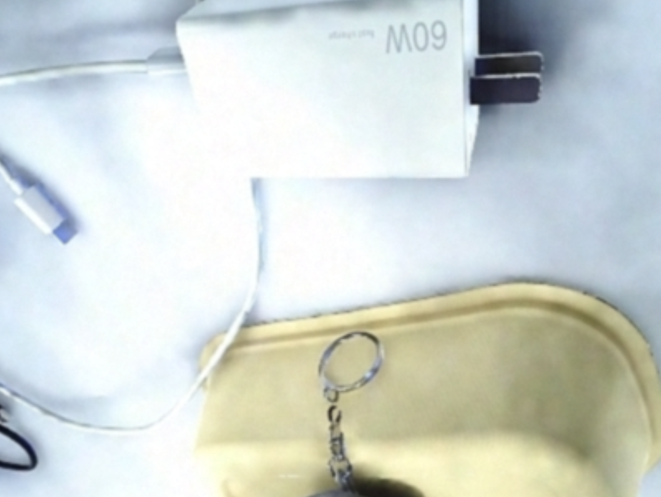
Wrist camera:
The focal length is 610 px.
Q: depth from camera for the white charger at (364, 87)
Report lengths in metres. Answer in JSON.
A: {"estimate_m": 0.140}
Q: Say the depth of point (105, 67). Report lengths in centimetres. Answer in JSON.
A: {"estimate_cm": 17.2}
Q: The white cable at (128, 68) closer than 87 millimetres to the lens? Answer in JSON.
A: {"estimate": false}
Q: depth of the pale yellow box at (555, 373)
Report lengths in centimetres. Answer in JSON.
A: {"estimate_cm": 18.5}
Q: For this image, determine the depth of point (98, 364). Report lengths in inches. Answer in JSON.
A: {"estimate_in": 11.6}
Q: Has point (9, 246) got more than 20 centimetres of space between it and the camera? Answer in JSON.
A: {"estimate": true}
